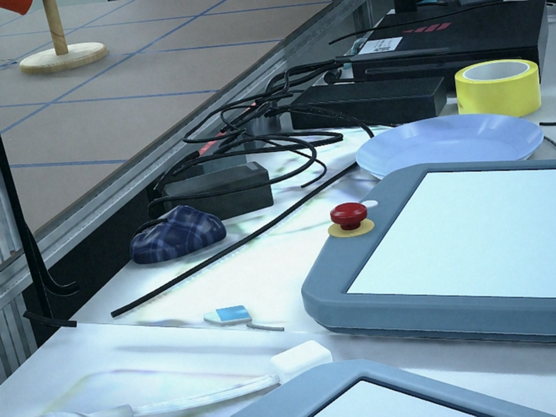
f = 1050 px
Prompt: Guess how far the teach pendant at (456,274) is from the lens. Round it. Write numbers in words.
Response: Eighty-one centimetres

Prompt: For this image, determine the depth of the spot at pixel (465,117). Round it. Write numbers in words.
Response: One hundred twenty-three centimetres

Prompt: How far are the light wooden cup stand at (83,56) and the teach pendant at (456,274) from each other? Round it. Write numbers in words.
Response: Ninety-two centimetres

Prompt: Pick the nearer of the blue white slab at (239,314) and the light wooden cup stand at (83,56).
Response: The blue white slab

